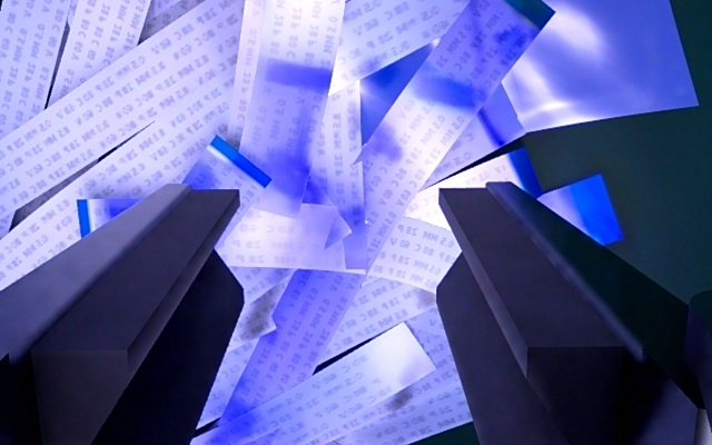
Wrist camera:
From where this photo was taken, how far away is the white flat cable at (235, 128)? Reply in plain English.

The z-distance from the camera to the white flat cable at (235, 128) is 180 mm.

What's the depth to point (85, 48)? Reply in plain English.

Point (85, 48) lies at roughly 186 mm from the camera.

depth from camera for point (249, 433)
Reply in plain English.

Point (249, 433) has a depth from the camera of 207 mm.

